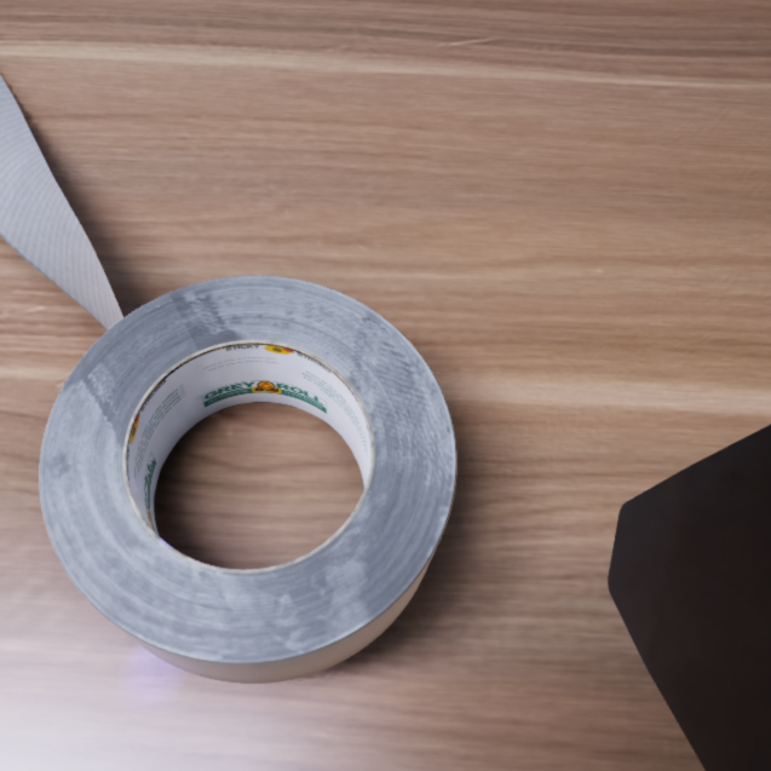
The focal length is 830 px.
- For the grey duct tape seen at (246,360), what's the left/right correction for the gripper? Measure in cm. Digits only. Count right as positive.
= -2.7
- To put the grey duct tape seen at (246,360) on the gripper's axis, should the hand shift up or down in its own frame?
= down
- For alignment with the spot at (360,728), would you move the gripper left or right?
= right
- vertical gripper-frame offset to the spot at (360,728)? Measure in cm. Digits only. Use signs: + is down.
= 15.9
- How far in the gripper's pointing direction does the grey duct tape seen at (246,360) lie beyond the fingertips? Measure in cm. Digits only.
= 19.4
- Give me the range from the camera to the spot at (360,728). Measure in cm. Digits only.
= 27.9
